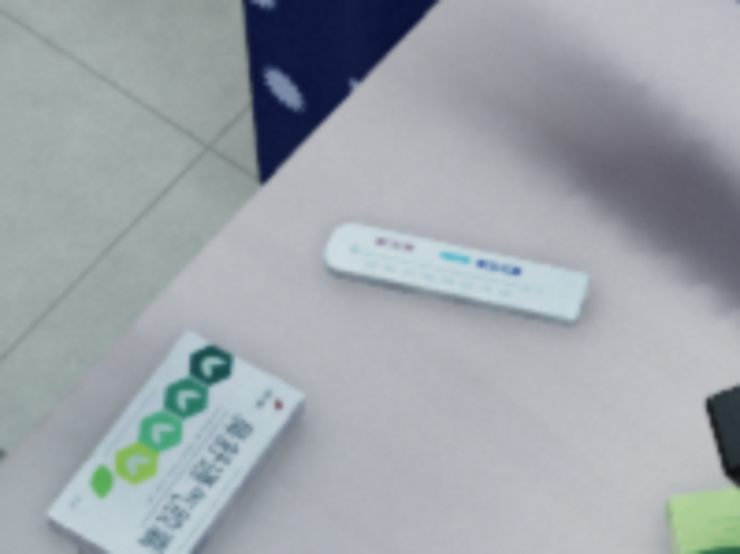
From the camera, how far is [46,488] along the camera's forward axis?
1294 millimetres

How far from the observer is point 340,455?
1.303 m

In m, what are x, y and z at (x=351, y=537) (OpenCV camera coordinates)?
(-0.009, 0.132, 1.278)

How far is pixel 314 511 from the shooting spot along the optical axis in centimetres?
128.6

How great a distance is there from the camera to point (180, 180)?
90.00 inches

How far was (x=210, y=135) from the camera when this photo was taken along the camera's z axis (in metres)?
2.311

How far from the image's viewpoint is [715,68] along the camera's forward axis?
56.15 inches

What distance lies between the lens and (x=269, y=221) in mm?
1379

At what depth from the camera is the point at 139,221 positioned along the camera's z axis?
2264 mm
